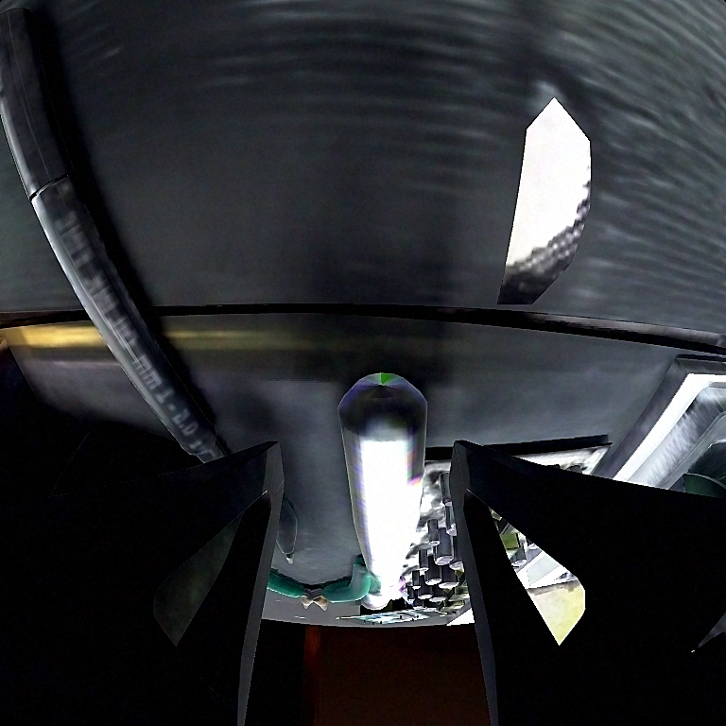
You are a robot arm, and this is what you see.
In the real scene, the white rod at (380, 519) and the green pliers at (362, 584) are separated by 9.7 cm, point to point.
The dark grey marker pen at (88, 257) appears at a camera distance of 5.5 cm.
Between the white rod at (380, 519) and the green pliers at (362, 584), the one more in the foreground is the white rod.
